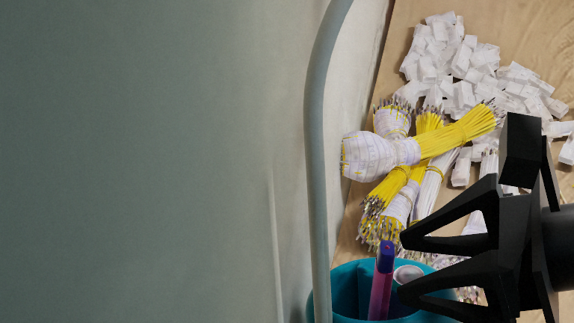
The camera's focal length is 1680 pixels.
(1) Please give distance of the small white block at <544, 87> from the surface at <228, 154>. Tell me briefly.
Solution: roughly 0.62 metres
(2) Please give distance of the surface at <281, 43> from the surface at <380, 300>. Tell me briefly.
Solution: roughly 0.21 metres
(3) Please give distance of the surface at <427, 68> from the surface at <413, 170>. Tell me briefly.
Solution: roughly 0.14 metres
